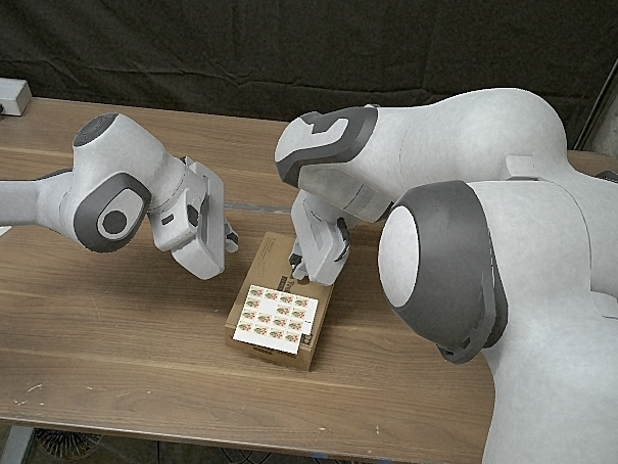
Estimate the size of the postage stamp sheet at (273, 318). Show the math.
Actual size: about 11.2 cm
Opposite edges: (242, 311), (311, 328)
Size in pixels = sqrt((311 - 242)^2 + (328 - 311)^2) = 71 px
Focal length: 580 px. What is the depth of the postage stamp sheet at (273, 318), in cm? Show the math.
Depth = focal length * actual size / size in pixels = 580 * 11.2 / 71 = 91.5 cm
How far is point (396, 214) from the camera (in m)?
0.38
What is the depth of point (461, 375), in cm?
94.8
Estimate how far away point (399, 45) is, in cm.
114.8
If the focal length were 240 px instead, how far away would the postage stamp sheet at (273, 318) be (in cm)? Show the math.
Depth = focal length * actual size / size in pixels = 240 * 11.2 / 71 = 37.9 cm
